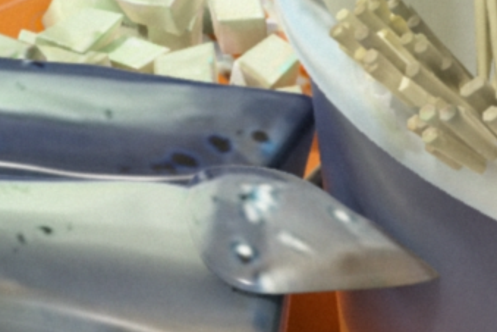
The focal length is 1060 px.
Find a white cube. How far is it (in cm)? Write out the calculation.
Location: (236, 28)
Edges: (212, 25), (265, 13)
Size in pixels = sqrt((265 - 212)**2 + (25 - 13)**2) = 54 px
Physical size ~ 2.6 cm
Distance = focal length * physical size / size in pixels = 1060 * 2.6 / 54 = 51.0 cm
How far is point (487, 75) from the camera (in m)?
0.34
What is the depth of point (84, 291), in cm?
25.3
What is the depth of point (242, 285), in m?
0.26
